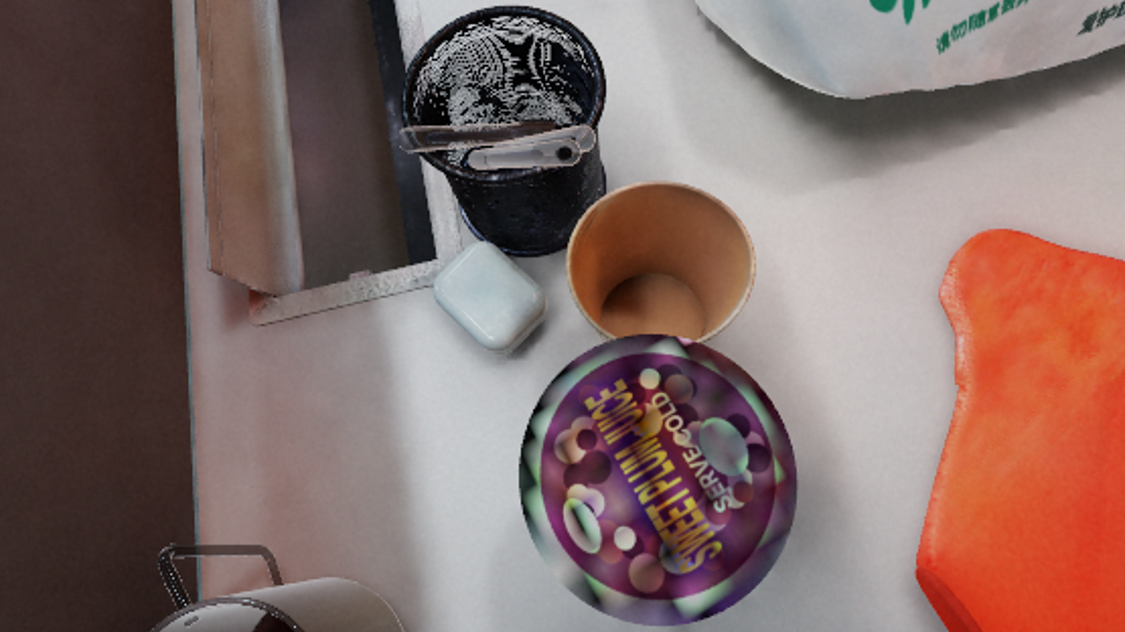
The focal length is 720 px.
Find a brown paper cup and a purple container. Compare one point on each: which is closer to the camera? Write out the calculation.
Brown paper cup: at (663, 278), depth ≈ 37.9 cm
Purple container: at (639, 428), depth ≈ 24.9 cm
Depths: 24.9 < 37.9
Closer to the camera: purple container
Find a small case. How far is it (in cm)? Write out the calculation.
Pixel: (471, 296)
Edge pixels: (452, 262), (528, 332)
Span in pixels = √((528 − 452)² + (332 − 262)²) = 103 px
Actual span ≈ 5.5 cm
Distance = focal length × actual span / span in pixels = 720 × 5.5 / 103 = 38.4 cm
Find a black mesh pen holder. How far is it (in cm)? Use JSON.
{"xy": [505, 203], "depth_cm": 33.5}
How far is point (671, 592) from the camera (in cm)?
23.1
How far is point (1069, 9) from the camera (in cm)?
34.0
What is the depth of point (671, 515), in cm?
23.9
